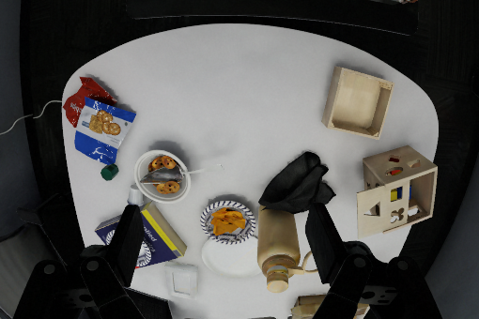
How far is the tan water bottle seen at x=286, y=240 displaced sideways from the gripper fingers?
127 mm right
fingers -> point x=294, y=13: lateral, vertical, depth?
132 mm right, 119 mm up and 369 mm forward
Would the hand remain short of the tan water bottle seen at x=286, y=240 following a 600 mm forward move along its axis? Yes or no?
no
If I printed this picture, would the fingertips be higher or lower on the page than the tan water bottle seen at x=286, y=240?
higher
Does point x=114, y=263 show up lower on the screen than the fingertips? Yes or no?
yes
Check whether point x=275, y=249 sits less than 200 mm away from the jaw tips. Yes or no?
no
